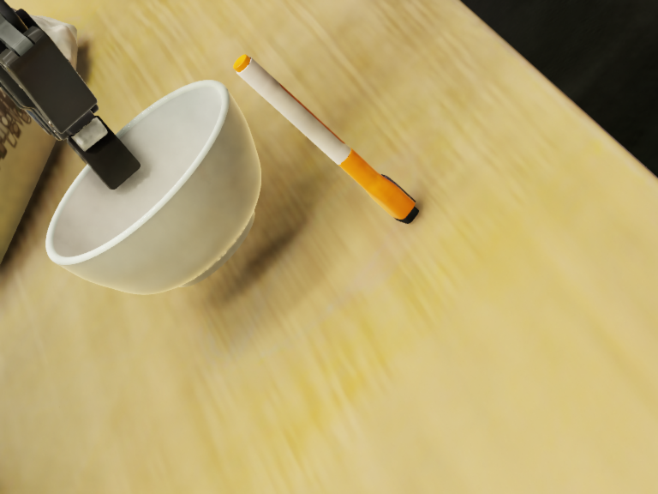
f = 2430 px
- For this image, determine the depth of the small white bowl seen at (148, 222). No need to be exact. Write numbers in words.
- one hundred twenty-two centimetres
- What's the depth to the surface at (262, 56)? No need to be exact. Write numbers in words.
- one hundred fifty-one centimetres
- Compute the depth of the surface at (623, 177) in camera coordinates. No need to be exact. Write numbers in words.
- one hundred eight centimetres
